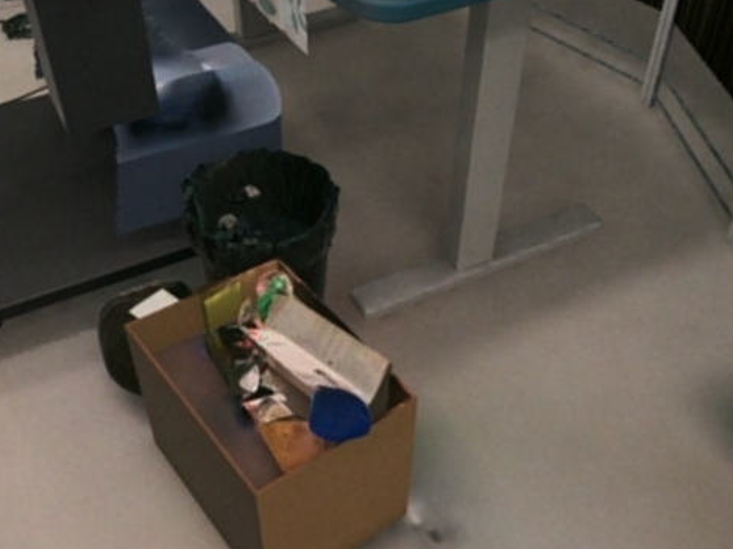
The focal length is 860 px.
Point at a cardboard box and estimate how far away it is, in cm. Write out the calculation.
Pixel: (300, 329)
Endpoints: (265, 323), (388, 404)
Size in pixels = √((388 - 265)² + (404 - 323)²) = 147 px
Real size ≈ 19.3 cm
Distance = focal length × real size / size in pixels = 860 × 19.3 / 147 = 112.9 cm
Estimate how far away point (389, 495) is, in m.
1.19
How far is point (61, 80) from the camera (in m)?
1.21
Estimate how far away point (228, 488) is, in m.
1.07
